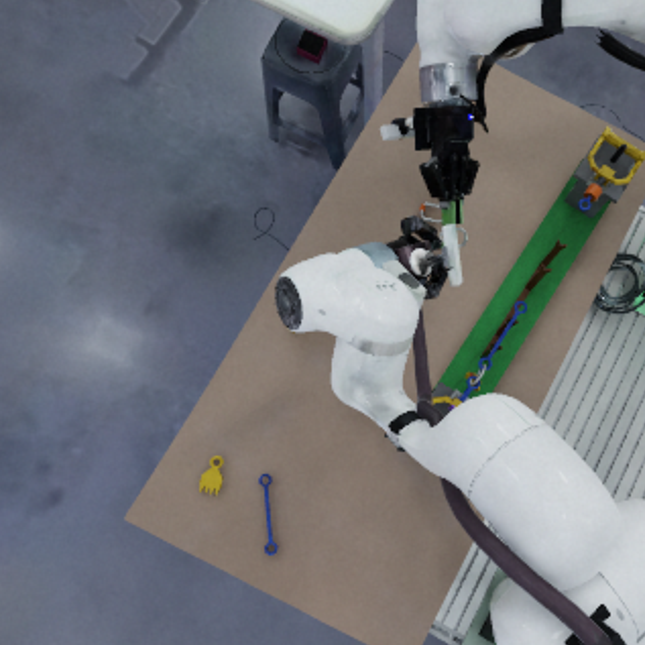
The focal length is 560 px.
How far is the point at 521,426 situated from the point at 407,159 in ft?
2.708

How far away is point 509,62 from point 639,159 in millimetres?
1434

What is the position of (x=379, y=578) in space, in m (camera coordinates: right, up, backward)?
(0.105, -0.472, -0.994)

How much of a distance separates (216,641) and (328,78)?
5.866 ft

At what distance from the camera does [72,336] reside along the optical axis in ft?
6.845

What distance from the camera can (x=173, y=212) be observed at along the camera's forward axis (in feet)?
7.146

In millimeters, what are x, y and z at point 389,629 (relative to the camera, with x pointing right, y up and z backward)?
(122, -558, -969)

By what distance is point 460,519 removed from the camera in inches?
20.76

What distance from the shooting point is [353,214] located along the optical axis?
1.182 meters

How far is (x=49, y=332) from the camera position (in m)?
2.096

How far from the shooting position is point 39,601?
1869mm

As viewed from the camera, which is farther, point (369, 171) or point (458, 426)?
point (369, 171)

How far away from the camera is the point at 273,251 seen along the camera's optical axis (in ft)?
6.929

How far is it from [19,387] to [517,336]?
1702mm

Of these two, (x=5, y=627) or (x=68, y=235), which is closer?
(x=5, y=627)

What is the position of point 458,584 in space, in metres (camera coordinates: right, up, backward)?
(0.281, -0.542, -1.089)

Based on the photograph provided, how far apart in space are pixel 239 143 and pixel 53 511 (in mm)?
1423

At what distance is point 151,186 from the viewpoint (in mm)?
2211

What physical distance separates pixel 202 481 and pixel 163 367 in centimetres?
102.9

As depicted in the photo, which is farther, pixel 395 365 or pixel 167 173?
pixel 167 173

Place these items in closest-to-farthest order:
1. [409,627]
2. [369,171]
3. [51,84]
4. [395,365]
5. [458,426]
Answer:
[458,426] < [395,365] < [409,627] < [369,171] < [51,84]

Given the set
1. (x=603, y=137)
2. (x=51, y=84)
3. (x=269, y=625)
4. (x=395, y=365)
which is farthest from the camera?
(x=51, y=84)

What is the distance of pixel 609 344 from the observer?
3.896ft
